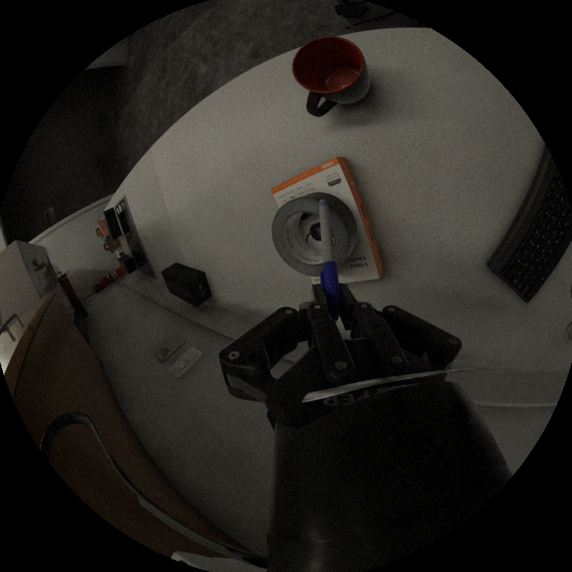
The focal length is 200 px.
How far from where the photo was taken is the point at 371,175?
256mm

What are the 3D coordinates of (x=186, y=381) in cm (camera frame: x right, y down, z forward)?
(-26.3, 25.3, 45.4)

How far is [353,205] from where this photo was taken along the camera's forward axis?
259 millimetres

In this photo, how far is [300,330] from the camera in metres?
0.123

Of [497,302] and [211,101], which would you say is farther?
[211,101]

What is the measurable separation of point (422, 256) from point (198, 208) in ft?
1.750

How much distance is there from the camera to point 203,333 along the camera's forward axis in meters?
0.621

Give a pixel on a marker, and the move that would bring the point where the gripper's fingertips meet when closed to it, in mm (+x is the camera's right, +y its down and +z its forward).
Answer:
(325, 213), offset (3, -82, 24)

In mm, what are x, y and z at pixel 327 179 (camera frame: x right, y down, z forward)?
(58, -150, 257)

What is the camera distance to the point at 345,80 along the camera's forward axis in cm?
17.6

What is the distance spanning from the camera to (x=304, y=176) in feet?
0.888

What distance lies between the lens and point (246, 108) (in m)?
0.277

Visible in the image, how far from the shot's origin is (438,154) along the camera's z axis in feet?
0.602

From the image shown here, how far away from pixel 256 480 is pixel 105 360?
0.748 meters

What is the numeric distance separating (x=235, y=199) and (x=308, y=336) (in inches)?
15.13

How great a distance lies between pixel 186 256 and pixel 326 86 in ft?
2.132

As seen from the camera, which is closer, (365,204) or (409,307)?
(365,204)

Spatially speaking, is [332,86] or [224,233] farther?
[224,233]
